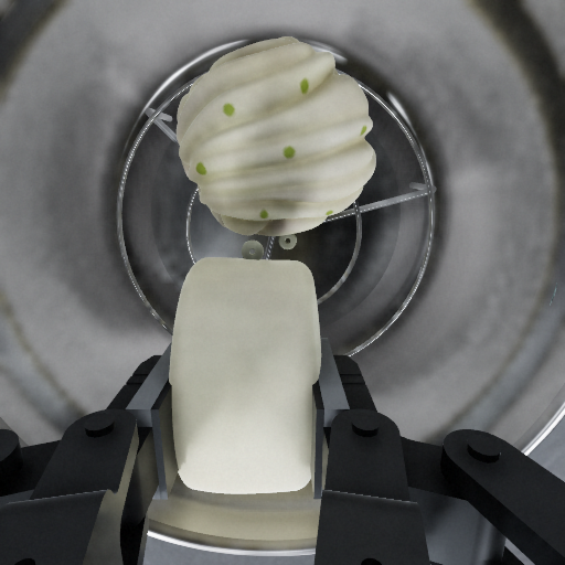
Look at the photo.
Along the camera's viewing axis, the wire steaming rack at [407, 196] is 134 mm out.
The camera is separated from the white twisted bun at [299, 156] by 99 mm.
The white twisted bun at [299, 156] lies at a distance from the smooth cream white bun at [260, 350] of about 49 mm.
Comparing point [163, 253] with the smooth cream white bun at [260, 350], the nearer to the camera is the smooth cream white bun at [260, 350].
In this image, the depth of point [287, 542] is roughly 108 mm.
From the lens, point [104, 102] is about 132 mm away.
